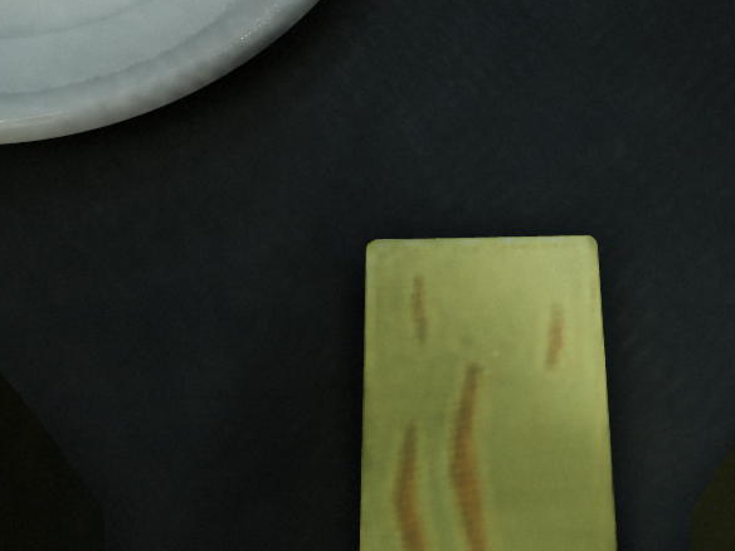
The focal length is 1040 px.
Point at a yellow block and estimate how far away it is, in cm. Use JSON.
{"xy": [461, 449], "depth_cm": 10.5}
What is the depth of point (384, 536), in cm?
10.2
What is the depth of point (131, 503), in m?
0.116
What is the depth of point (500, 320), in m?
0.109
